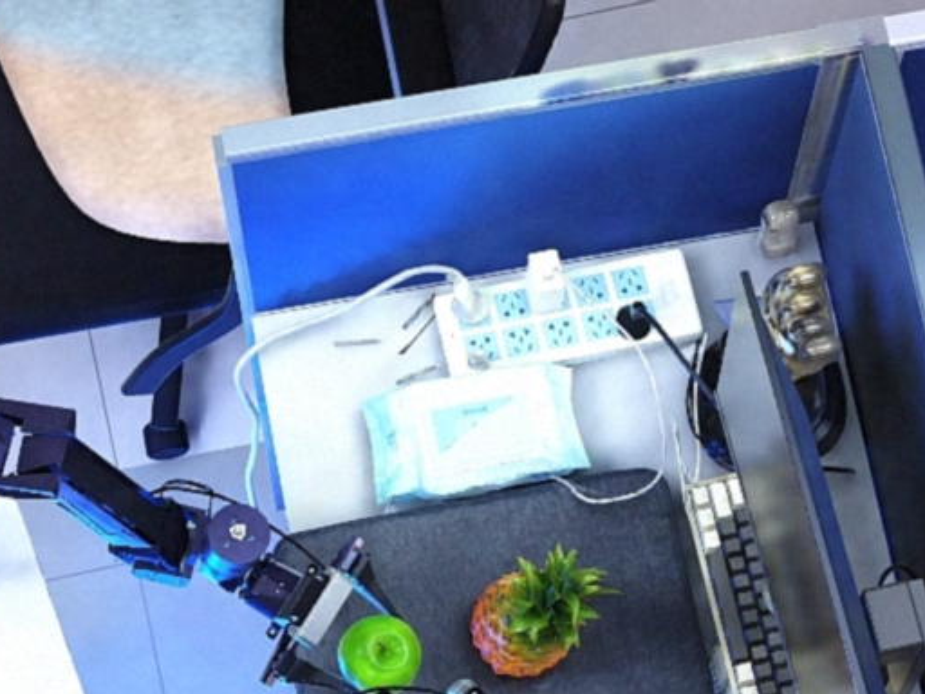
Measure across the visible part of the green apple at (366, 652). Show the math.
Actual span ≈ 8.1 cm
Opposite edges: (337, 655), (420, 648)
Span in pixels = √((420 − 337)² + (655 − 648)²) = 83 px
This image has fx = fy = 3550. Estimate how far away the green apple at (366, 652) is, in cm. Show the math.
Distance = focal length × actual span ÷ span in pixels = 3550 × 8.1 ÷ 83 = 346.4 cm
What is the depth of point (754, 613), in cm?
357.5
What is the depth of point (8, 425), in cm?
327.5
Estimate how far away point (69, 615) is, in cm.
438.8
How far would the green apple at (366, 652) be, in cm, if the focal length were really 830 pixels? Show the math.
Distance = focal length × actual span ÷ span in pixels = 830 × 8.1 ÷ 83 = 81.0 cm
